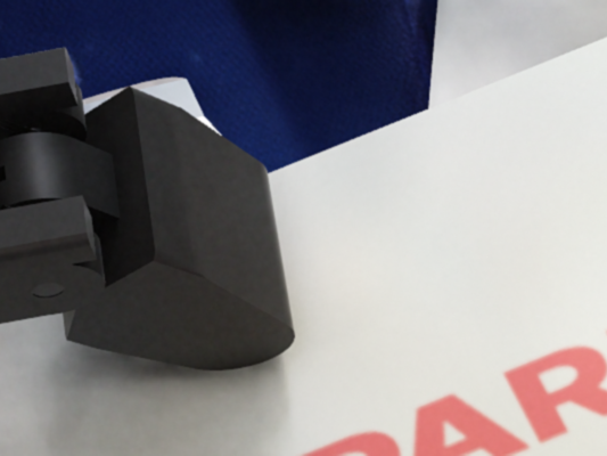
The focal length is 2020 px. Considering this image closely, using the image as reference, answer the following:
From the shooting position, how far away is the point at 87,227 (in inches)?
14.06

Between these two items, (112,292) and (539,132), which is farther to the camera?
(539,132)

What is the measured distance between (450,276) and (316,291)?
1.13 inches

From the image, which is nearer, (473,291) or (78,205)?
(78,205)

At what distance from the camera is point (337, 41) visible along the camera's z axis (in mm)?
644

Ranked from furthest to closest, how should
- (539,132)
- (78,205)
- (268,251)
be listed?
1. (539,132)
2. (268,251)
3. (78,205)

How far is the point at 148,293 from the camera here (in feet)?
1.254

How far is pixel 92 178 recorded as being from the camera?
0.378 metres

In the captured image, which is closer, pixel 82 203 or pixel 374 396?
pixel 82 203

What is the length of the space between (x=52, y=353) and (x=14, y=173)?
0.067 meters

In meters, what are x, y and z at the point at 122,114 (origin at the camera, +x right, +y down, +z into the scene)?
(-0.035, -0.022, 0.387)

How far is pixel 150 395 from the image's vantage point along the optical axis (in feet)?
1.378

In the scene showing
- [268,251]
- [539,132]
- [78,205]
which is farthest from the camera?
[539,132]

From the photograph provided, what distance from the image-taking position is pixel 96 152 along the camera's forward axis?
0.382m

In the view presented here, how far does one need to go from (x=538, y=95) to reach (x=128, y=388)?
4.40 inches

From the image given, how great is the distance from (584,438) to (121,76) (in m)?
0.270

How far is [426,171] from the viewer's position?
441mm

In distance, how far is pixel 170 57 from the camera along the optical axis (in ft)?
2.105

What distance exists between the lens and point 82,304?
378 mm

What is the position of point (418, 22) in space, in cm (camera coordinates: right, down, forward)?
(3.7, -6.6, 64.7)

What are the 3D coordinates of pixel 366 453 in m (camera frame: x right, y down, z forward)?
(0.013, 0.046, 0.412)

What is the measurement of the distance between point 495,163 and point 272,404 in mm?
74

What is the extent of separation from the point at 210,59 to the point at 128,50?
26 millimetres
